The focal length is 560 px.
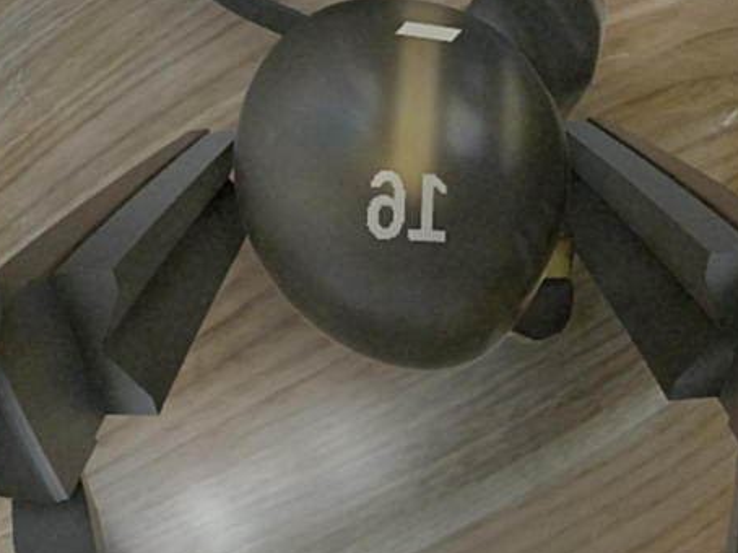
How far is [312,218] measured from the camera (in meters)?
0.088

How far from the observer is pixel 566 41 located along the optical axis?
93 millimetres

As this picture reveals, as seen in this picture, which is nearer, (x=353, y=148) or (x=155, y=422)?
(x=353, y=148)

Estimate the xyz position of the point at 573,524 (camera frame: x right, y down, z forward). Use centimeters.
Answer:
(5.6, 6.6, 13.5)

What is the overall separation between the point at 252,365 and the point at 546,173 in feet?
0.301

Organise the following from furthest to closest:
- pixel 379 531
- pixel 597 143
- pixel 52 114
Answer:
pixel 52 114
pixel 379 531
pixel 597 143

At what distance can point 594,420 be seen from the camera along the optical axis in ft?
0.456

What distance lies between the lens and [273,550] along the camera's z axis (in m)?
0.137

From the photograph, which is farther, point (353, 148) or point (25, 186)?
point (25, 186)

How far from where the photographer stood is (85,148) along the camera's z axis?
155 mm

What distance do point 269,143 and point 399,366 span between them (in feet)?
0.141

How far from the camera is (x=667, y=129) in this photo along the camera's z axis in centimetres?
15.0

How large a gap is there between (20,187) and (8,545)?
4.52 inches

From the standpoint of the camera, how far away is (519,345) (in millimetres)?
142

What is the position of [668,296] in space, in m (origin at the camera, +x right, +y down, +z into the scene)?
(0.038, 0.002, 0.065)

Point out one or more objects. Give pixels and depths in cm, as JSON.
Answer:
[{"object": "black tape measure", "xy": [403, 119], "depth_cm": 8.9}]

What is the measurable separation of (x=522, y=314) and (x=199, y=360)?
3.56 inches

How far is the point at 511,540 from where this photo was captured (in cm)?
13.5
